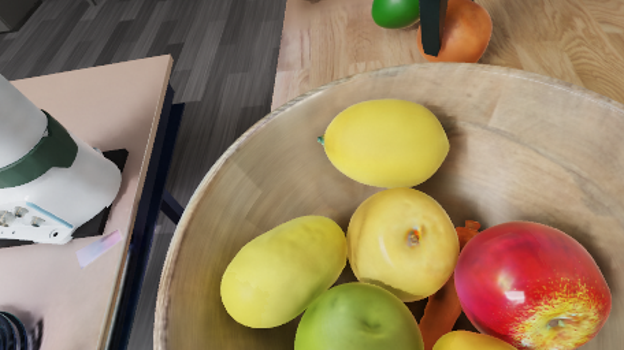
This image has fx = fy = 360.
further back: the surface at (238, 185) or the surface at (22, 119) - The surface at (22, 119)
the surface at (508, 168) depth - 0.27 m
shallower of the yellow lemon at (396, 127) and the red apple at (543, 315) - The red apple
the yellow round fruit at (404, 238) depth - 0.22 m
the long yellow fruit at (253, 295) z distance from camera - 0.20 m
